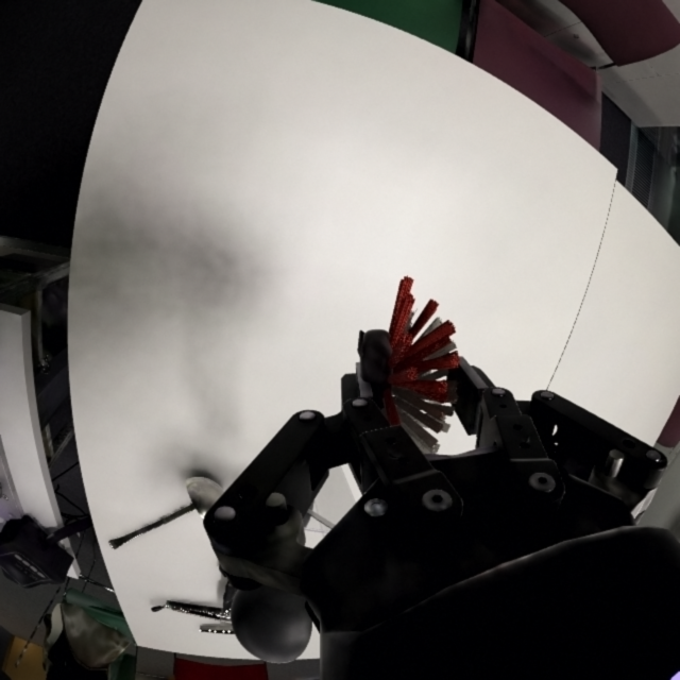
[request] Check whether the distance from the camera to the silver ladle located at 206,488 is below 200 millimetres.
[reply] nope
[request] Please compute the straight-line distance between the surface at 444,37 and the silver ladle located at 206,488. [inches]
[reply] 37.2 inches
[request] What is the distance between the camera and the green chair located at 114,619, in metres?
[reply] 0.968 metres
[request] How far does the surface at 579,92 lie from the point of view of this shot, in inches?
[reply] 24.9 inches
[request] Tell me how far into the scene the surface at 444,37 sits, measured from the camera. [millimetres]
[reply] 534 millimetres
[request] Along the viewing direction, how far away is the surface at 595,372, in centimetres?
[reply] 57.6 centimetres
